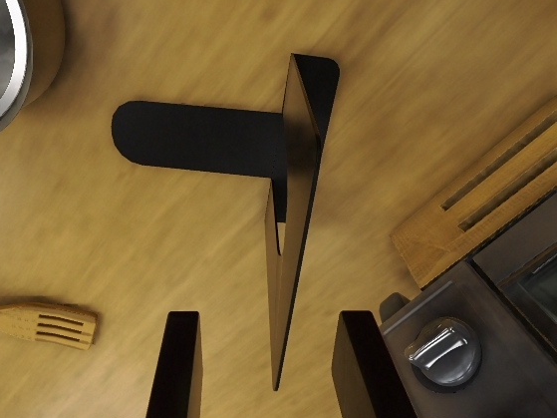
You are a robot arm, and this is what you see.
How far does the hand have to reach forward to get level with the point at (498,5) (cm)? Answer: Close to 19.1 centimetres.
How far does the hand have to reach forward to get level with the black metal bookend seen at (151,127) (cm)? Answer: Close to 19.4 centimetres.
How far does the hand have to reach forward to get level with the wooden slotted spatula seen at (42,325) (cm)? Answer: Close to 19.4 centimetres.
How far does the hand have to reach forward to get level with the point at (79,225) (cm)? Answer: Close to 20.0 centimetres.
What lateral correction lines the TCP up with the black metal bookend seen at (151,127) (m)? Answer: That's 0.066 metres left.
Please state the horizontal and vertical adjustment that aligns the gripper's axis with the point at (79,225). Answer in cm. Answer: To line the gripper up with the point at (79,225) in its own frame, it should move 13.2 centimetres left and 8.2 centimetres down.
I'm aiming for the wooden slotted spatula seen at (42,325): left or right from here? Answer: Looks like left.
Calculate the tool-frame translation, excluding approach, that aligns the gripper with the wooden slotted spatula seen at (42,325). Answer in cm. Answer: It's 18.3 centimetres left and 18.2 centimetres down in the gripper's frame.
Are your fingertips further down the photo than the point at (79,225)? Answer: Yes.
